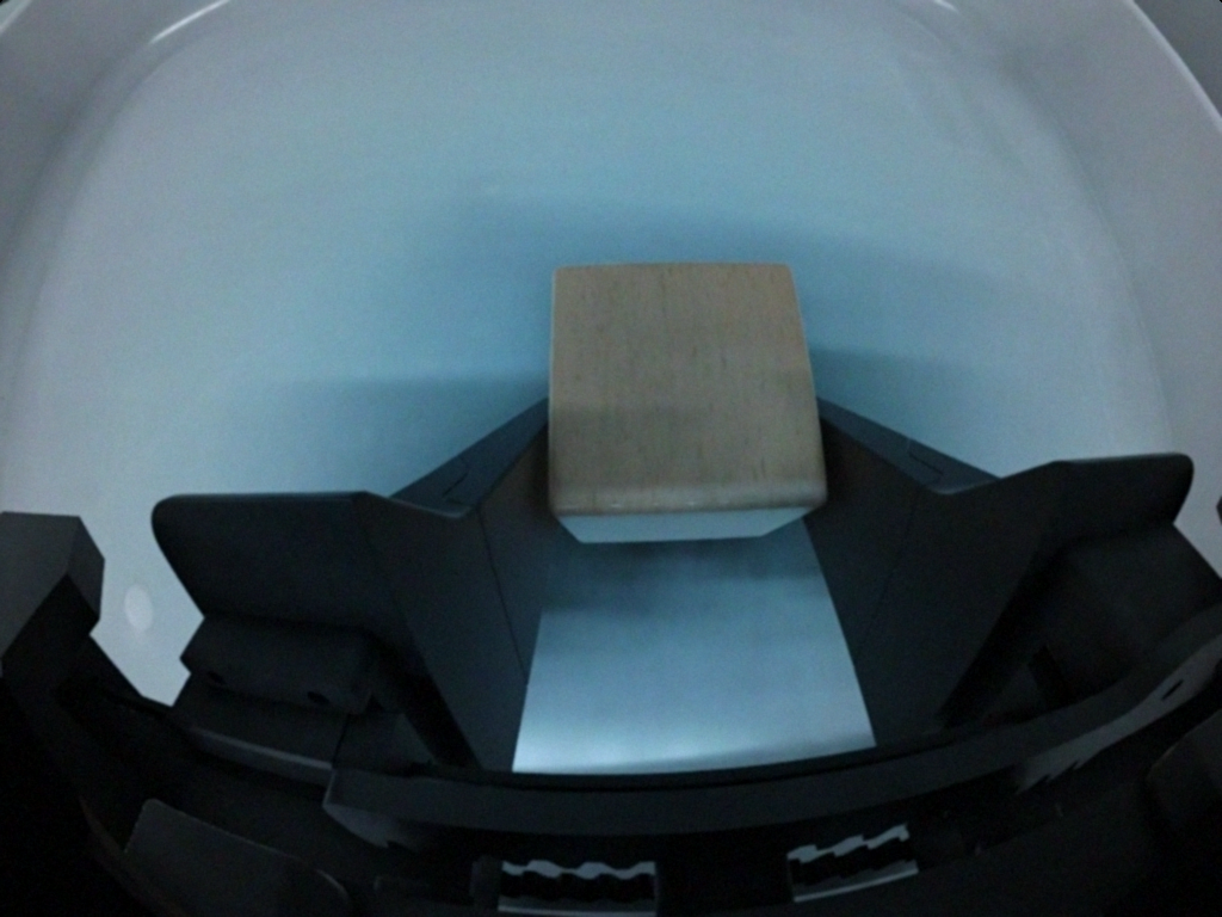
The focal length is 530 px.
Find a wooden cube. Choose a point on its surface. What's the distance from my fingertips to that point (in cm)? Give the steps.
Where the fingertips would meet: pixel (663, 417), depth ~ 11.0 cm
Wooden cube: pixel (679, 439), depth ~ 8.2 cm
Forward = object depth - fingertip depth = 8.2 - 11.0 = -2.8 cm
Right of the fingertips ~ 0.0 cm
Down from the fingertips ~ 0.6 cm
Total distance = sqrt(forward**2 + right**2 + down**2) = sqrt((-2.8)**2 + 0.0**2 + 0.6**2) = 2.9 cm
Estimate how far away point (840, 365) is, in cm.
14.7
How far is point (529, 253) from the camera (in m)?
0.149
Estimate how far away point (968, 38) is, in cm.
18.6
